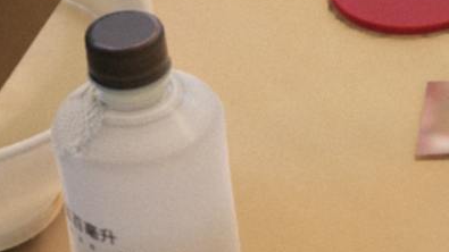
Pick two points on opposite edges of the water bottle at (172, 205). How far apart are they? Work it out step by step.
Physical size ≈ 6.3 cm
Edge pixels: (66, 218), (234, 198)
Apparent size = √((234 − 66)² + (218 − 198)²) = 169 px
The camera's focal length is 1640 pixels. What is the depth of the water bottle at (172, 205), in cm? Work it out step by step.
Depth = focal length × physical size ÷ apparent size = 1640 × 6.3 ÷ 169 = 61.1 cm
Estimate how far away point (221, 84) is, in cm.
87.5
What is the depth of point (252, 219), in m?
0.78
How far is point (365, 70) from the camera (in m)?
0.87
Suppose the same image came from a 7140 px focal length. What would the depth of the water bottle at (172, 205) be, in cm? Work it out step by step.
Depth = focal length × physical size ÷ apparent size = 7140 × 6.3 ÷ 169 = 266.2 cm
